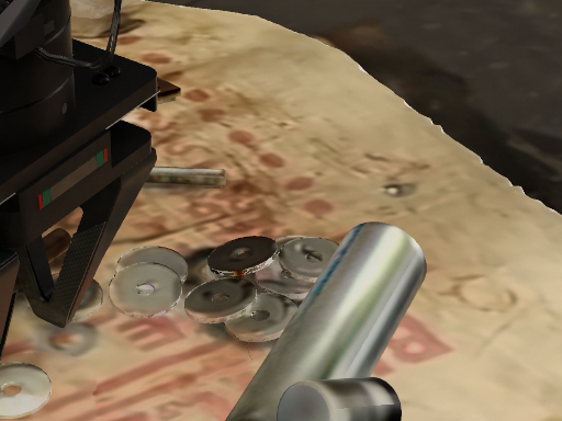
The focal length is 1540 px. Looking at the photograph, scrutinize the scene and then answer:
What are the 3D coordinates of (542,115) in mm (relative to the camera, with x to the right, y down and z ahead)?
(125, -45, 733)

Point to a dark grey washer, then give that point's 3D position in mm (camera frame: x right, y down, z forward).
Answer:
(261, 246), at (-8, 14, 612)

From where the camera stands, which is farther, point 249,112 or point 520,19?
point 520,19

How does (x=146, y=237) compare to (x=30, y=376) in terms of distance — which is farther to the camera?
(x=146, y=237)

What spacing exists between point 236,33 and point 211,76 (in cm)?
4.4

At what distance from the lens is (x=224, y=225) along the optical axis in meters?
0.636

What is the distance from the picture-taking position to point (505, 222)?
63.6 centimetres

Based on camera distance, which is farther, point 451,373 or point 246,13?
point 246,13

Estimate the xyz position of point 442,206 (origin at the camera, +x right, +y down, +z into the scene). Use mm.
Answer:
(68, -2, 647)

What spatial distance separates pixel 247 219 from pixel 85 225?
132 mm

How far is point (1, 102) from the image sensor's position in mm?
448

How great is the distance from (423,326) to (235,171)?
0.424ft

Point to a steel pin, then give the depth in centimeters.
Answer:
(160, 175), 65.4 centimeters

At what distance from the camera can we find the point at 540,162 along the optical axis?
0.699m

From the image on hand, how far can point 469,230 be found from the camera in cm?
63.1

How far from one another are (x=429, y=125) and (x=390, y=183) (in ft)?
0.168

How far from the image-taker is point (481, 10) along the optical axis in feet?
2.683

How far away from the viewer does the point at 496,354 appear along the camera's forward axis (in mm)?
564

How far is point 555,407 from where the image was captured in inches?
21.22
